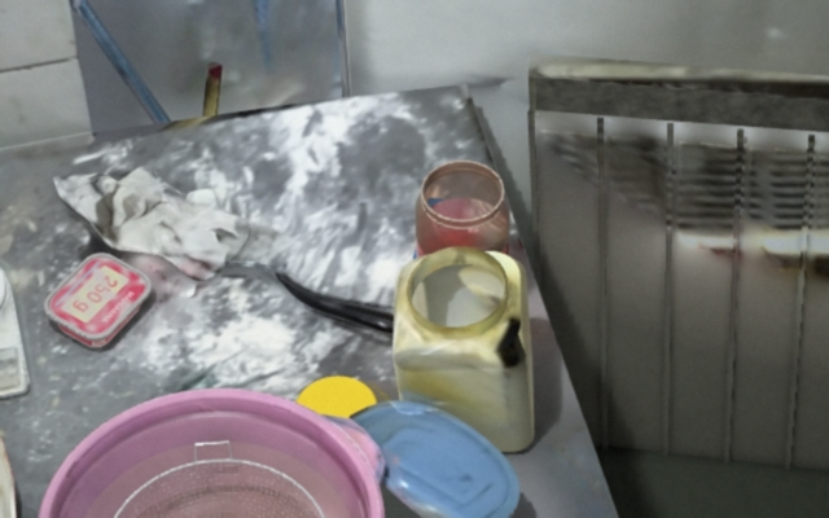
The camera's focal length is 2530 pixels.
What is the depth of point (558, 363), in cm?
298.1
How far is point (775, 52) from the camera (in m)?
3.43
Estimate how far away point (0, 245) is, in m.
3.12
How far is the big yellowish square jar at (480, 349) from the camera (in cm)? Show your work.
Physical span ≈ 15.1 cm
Endpoints: (392, 349), (530, 349)
Apparent span = 530 - 392 = 138 px
Distance = focal length * physical span / apparent span = 2530 * 15.1 / 138 = 276.8 cm
